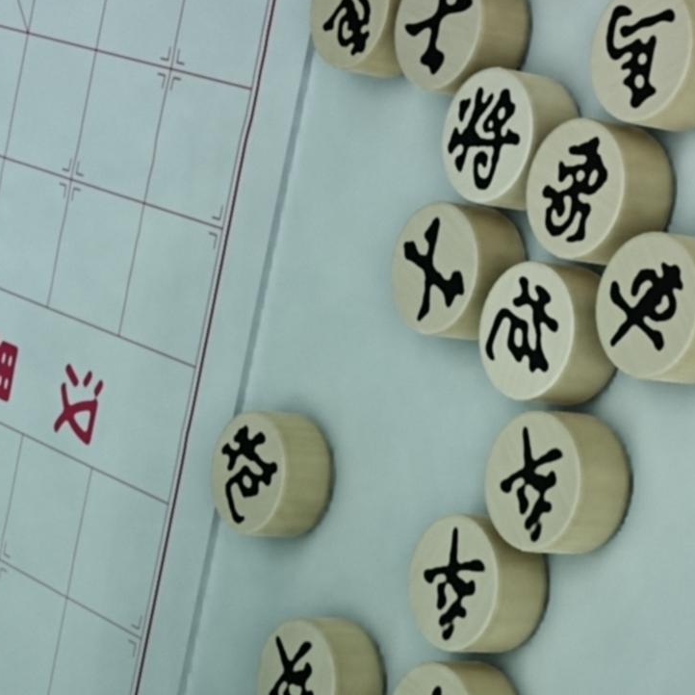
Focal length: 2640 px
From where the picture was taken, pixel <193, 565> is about 21.8 inches away.
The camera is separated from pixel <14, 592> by 23.9 inches.
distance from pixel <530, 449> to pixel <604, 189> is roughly 1.9 inches
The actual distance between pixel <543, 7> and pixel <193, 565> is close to 5.7 inches.
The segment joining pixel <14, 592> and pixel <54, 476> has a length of 1.2 inches.
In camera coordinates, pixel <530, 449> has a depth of 18.2 inches.
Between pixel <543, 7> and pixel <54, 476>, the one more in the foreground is pixel <543, 7>.
